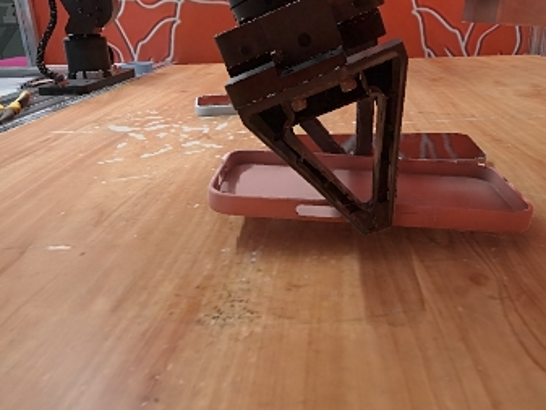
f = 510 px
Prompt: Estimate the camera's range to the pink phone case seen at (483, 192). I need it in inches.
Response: 11 inches

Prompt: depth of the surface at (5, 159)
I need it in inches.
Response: 16 inches

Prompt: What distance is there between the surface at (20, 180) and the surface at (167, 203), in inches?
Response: 5 inches

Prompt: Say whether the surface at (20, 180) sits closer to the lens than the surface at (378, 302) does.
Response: nope

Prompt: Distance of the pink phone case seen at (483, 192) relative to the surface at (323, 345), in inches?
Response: 6 inches

